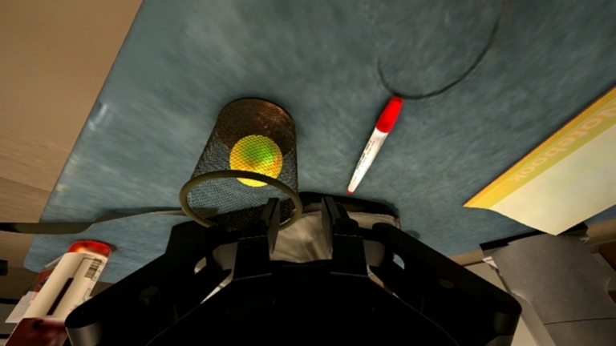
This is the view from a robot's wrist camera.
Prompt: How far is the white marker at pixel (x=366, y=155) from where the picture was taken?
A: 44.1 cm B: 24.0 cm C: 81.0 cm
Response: B

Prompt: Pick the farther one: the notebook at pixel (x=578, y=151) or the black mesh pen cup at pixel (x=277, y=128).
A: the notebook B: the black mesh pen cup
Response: A

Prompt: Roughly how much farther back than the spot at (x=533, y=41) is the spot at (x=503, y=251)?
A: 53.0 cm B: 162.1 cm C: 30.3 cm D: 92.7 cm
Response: C

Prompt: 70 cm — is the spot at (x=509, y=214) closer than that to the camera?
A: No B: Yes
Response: B

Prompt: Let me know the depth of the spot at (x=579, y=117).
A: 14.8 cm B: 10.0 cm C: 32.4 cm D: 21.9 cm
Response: D

